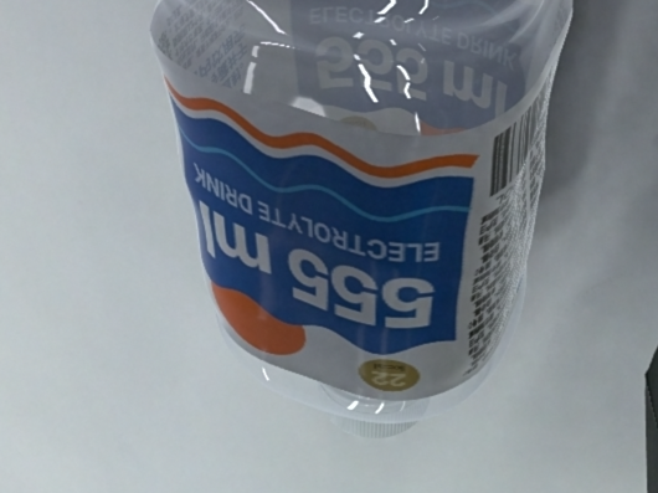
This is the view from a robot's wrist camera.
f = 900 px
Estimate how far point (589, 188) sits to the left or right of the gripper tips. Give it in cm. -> Right: 5.8 cm
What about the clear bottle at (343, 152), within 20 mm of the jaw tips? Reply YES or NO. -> NO
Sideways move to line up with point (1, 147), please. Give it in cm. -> Left: 11.8 cm
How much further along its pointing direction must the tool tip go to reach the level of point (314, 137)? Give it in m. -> Roughly 0.038 m
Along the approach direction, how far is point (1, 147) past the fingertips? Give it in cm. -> Roughly 16.9 cm
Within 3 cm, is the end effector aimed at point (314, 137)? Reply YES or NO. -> YES
